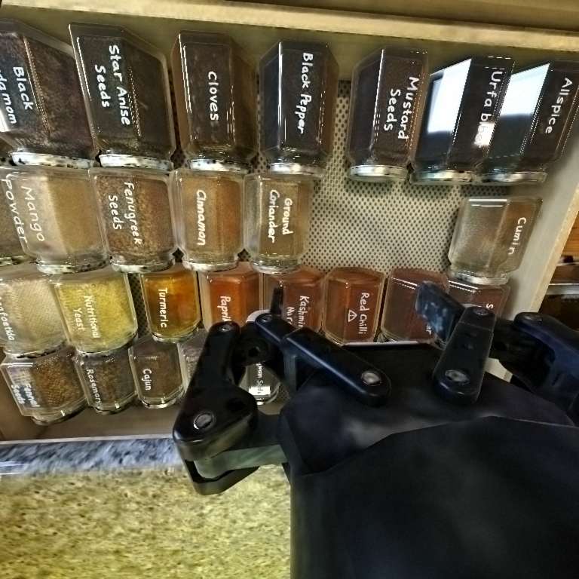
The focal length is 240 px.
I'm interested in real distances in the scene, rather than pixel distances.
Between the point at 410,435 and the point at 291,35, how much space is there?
27.6 cm

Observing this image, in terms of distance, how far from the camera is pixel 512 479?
32mm

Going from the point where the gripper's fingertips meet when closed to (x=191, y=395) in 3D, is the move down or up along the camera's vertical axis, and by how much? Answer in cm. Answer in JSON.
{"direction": "down", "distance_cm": 3.4}

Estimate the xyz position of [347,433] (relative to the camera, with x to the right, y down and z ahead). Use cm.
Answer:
(1.5, 3.9, 6.4)

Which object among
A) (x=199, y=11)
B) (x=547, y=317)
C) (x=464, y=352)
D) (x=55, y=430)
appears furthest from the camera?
(x=55, y=430)

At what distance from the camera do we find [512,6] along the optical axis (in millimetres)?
179

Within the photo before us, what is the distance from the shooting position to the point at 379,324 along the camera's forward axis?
0.37 metres

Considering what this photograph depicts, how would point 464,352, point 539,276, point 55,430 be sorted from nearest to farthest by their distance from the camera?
point 464,352, point 539,276, point 55,430

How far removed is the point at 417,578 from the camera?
0.03 meters

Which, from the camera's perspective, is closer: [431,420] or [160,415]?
[431,420]

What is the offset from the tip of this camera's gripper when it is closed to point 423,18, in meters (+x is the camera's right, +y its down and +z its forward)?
(0.065, -0.213, 0.018)

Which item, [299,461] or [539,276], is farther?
[539,276]

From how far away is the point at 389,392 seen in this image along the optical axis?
0.07 m

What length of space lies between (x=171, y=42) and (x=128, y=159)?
0.10 meters

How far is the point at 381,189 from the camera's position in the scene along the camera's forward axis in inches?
11.86

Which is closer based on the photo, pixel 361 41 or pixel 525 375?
pixel 525 375

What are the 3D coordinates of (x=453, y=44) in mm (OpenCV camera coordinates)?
(136, -203, 197)

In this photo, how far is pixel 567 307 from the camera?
448 millimetres

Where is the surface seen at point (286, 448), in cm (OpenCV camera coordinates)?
(-0.1, 4.4, 6.6)

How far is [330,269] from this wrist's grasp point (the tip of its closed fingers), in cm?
16.6

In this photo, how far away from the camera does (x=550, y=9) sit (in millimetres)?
180

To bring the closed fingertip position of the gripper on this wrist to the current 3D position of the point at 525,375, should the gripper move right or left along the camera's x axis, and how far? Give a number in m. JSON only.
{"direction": "right", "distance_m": 0.062}

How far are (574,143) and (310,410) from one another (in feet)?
1.25

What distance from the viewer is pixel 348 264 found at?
0.33 metres

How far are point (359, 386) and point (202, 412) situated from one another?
0.05 meters

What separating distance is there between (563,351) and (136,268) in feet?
1.02

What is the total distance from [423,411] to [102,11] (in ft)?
1.03
